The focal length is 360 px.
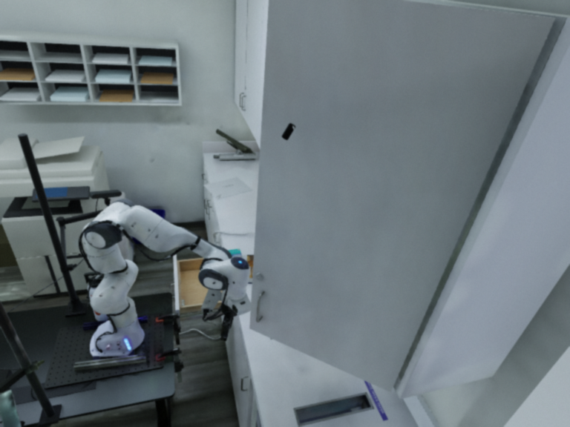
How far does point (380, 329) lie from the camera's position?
895mm

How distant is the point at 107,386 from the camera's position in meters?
1.486

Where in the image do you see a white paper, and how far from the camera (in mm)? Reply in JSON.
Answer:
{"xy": [217, 187], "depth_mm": 2788}

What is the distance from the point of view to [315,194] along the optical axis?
792 millimetres

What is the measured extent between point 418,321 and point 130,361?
127.0 centimetres

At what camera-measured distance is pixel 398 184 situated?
701mm

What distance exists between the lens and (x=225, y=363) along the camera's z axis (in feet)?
8.209

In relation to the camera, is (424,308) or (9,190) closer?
(424,308)

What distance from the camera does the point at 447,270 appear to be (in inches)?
29.94

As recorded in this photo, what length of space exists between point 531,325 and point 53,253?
2862 mm

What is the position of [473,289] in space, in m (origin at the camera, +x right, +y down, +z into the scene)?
(0.401, 0.162, 0.770)

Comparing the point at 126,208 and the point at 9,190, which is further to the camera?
the point at 9,190

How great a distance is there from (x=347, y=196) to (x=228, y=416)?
1984 mm

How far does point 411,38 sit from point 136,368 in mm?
1596

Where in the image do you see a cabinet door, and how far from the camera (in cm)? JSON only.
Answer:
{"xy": [242, 74], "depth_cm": 268.7}

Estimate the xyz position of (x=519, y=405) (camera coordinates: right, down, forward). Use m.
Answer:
(0.633, 0.518, 0.977)

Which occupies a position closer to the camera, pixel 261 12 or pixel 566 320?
pixel 566 320

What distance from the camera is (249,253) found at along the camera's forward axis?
2161 millimetres

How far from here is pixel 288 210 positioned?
0.844 meters
